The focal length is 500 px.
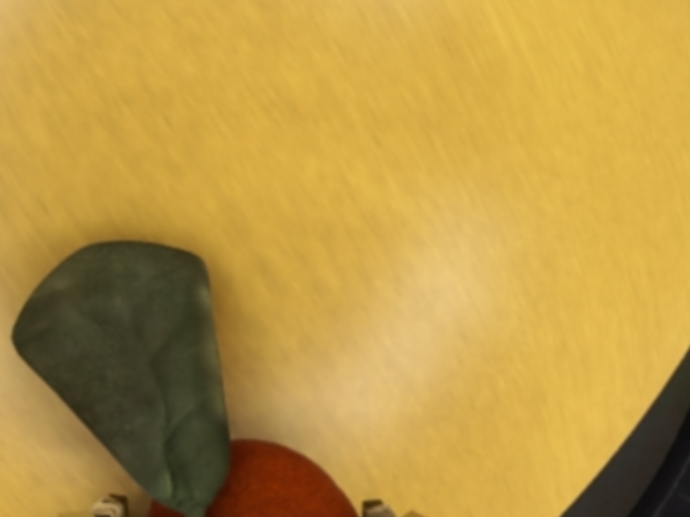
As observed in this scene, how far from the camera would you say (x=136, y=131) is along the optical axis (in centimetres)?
15.6

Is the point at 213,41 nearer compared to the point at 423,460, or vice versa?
the point at 213,41

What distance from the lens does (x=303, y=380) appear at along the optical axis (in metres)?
0.192

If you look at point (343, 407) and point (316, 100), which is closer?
point (316, 100)

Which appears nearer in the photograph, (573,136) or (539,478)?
(573,136)

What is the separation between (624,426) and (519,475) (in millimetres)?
98

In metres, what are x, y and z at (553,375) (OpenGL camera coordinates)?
(0.114, -0.062, -0.249)

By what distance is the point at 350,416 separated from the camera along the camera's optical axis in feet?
0.665

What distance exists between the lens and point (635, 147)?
257 mm

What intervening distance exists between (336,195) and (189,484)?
0.115 meters

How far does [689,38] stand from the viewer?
0.915 ft

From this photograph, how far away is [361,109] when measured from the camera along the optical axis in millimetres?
187

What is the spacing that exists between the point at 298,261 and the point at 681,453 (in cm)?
57.1

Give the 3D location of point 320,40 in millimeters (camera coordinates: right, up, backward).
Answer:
(-8, 83, -177)

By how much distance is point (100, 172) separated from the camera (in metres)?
0.153

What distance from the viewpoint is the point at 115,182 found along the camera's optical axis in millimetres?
156

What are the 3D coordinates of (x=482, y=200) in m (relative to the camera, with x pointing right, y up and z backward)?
(0.061, 0.025, -0.214)

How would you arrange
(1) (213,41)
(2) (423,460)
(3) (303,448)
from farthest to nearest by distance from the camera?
(2) (423,460) → (3) (303,448) → (1) (213,41)

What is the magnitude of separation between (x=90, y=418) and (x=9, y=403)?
6.4 cm

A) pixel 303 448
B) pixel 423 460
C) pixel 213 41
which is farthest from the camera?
pixel 423 460

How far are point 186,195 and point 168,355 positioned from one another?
0.061 meters

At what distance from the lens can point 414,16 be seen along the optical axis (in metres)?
0.192

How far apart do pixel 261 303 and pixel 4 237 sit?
9.7 cm
